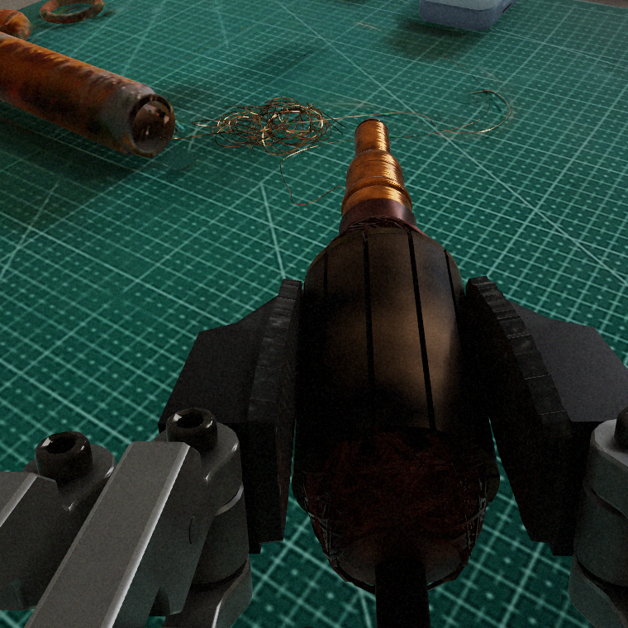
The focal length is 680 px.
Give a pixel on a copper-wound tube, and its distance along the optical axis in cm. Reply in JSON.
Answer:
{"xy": [68, 93], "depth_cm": 28.4}

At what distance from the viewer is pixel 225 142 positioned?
0.299 m

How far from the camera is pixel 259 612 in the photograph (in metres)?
0.153

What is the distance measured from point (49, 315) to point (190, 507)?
17.9cm

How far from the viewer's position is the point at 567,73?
0.335m

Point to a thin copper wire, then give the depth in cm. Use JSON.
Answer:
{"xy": [287, 129], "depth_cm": 29.0}

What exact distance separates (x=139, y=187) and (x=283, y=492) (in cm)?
21.2

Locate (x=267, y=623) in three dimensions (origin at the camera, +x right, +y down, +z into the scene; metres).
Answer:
(-0.010, 0.069, 0.151)

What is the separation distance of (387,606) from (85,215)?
0.701 feet

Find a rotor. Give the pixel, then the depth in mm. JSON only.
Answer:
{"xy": [378, 468], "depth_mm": 95}

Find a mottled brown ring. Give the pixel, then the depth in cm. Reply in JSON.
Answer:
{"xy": [74, 17], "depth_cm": 40.0}

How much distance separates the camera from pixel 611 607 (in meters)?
0.074

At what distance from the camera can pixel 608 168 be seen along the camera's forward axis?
0.899 ft

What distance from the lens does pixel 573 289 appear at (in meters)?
0.225

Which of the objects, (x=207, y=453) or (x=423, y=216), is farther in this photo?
(x=423, y=216)

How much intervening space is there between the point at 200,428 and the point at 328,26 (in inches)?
14.16

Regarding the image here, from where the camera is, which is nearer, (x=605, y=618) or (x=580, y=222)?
(x=605, y=618)

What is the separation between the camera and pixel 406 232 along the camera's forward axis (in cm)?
12.8

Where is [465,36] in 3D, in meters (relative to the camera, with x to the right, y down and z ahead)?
(0.082, -0.150, 0.370)

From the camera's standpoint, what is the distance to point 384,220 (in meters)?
0.137
